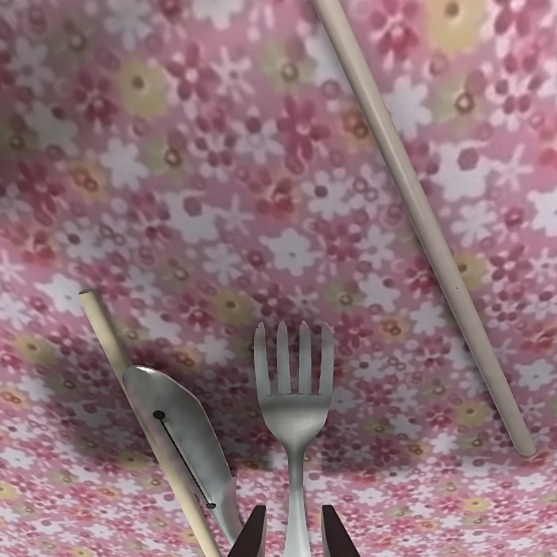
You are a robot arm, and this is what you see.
| the silver metal utensil at (172, 413) depth estimate | 9.9 centimetres. |
| measured depth of pixel (365, 90) | 6.2 centimetres. |
| real distance the steel fork at (301, 410) to pixel (208, 432) | 3.5 centimetres. |
| farther target (pixel (281, 359), the beige chopstick at (386, 137)) | Pixel (281, 359). |
